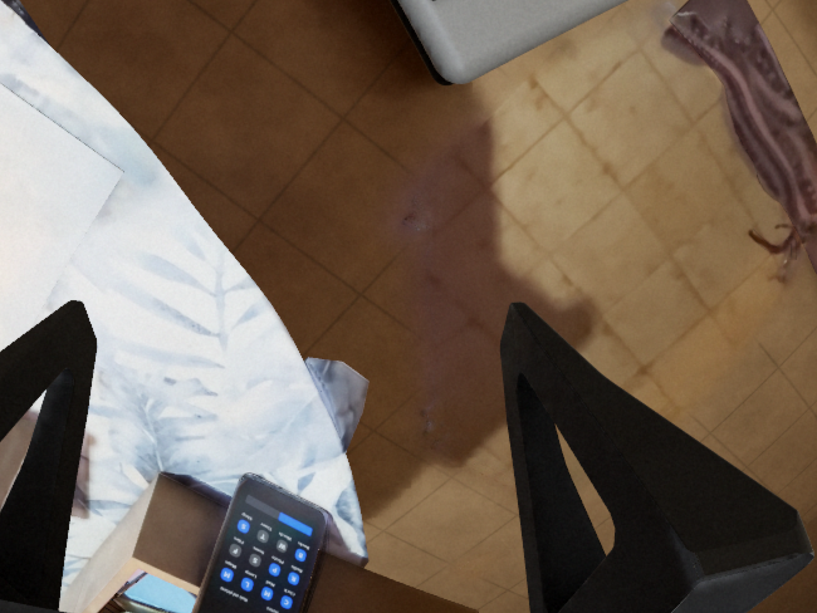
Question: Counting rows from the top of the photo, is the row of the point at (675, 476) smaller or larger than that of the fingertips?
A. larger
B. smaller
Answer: A. larger

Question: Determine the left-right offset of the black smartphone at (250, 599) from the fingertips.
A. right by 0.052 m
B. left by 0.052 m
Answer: B. left by 0.052 m

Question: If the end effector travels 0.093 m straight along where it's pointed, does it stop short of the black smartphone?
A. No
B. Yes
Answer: A. No

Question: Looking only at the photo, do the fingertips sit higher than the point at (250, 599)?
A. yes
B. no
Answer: A. yes

